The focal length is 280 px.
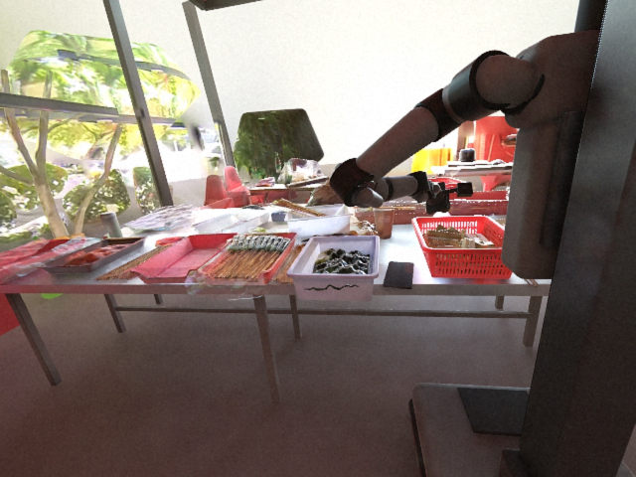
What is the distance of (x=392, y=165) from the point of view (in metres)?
0.576

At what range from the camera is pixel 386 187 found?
668mm

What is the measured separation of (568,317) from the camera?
0.455 metres

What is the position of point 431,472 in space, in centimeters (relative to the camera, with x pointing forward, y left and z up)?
(70.4, -28.4, -58.3)

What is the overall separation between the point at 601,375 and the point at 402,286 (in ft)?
1.392

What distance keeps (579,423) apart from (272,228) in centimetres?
130.3

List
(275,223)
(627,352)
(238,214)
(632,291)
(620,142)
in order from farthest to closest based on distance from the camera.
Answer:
(238,214) > (275,223) > (627,352) > (632,291) > (620,142)

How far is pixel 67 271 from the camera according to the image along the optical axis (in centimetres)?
113.4

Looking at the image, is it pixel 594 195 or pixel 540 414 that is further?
pixel 540 414

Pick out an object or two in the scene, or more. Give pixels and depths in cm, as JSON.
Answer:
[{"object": "white plastic bin", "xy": [361, 292], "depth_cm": 74.3}, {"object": "empty red tray", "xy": [186, 251], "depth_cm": 123.4}, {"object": "black rectangular slab", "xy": [402, 279], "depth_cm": 84.2}, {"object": "red plastic basket", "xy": [485, 224], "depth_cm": 103.0}]

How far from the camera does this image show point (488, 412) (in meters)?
0.814

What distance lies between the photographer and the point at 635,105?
33.1 centimetres

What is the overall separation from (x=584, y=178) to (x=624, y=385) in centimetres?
32.4

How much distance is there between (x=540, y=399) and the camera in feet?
1.777

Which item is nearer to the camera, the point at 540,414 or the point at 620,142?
the point at 620,142

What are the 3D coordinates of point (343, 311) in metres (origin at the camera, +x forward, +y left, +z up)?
(1.404, -0.126, -0.363)

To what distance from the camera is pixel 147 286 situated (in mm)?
987

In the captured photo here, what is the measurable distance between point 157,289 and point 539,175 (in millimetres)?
1099
